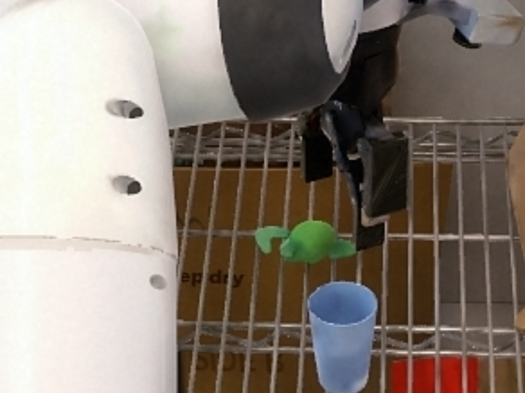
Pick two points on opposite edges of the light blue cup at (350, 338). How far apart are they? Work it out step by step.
Real span: about 4.3 cm
Edge pixels: (313, 338), (373, 338)
Apparent span = 373 - 313 = 60 px
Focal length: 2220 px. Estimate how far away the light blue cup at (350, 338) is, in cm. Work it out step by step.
Depth = focal length * real span / apparent span = 2220 * 4.3 / 60 = 159.1 cm
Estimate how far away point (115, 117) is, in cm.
81.8
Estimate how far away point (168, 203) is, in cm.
83.8
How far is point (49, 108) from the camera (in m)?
0.808
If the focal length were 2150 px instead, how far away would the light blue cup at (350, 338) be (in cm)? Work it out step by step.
Depth = focal length * real span / apparent span = 2150 * 4.3 / 60 = 154.1 cm
